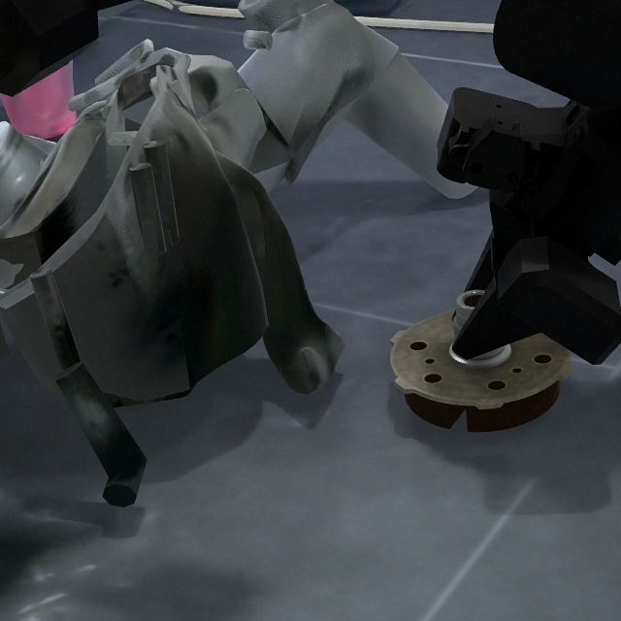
farther one between pixel <234, 84> and pixel <81, 266>: pixel <234, 84>
distance camera to the grey engine case at <149, 214> (metres): 0.868
pixel <346, 72> range from camera (metres): 1.111
camera range to pixel <310, 132> (metres): 1.120
